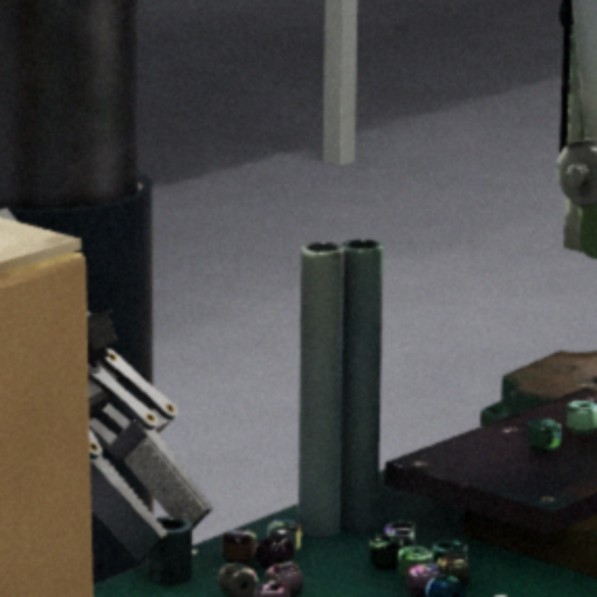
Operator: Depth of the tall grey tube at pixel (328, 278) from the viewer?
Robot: 6.4 feet
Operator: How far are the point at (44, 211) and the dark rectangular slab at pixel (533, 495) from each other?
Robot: 1.8 feet
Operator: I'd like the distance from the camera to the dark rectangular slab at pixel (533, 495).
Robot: 6.4 feet
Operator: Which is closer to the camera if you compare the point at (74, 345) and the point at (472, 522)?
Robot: the point at (74, 345)
